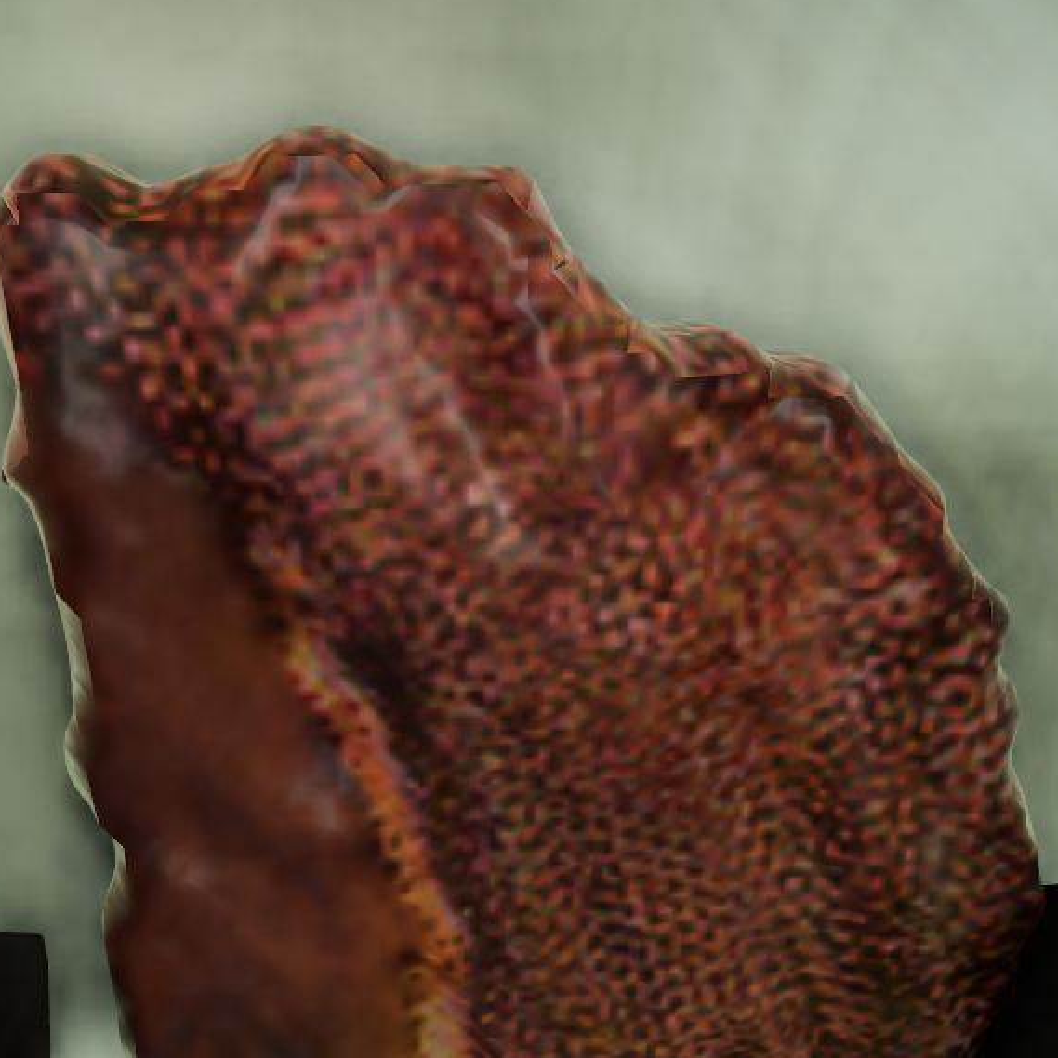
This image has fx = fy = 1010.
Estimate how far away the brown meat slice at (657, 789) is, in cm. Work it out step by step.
Physical span ≈ 6.1 cm
Endpoints: (106, 897), (1018, 720)
Span in pixels = √((1018 - 106)² + (897 - 720)²) = 929 px
Distance from the camera = focal length · physical span / span in pixels = 1010 · 6.1 / 929 = 6.6 cm
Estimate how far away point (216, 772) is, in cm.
6.4
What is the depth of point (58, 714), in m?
0.075
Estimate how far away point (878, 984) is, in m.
0.073
